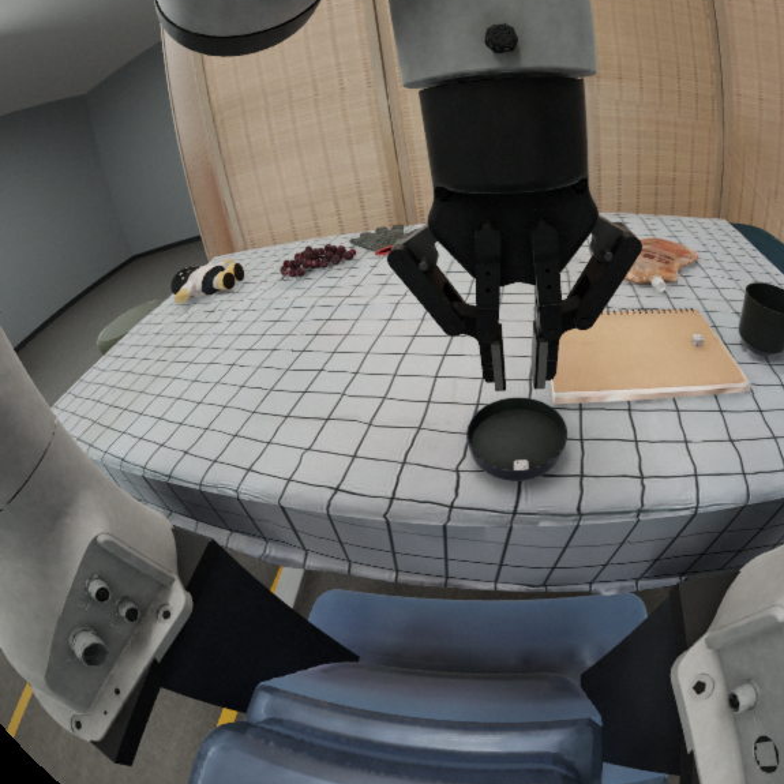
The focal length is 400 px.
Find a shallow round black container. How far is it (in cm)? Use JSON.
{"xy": [496, 443], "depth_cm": 31.5}
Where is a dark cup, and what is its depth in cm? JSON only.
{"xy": [768, 312], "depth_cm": 31.0}
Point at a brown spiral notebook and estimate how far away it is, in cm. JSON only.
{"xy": [656, 341], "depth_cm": 38.6}
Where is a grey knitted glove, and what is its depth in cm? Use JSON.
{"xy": [370, 242], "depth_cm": 77.2}
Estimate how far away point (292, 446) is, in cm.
34.8
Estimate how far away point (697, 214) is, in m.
0.953
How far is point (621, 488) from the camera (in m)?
0.262
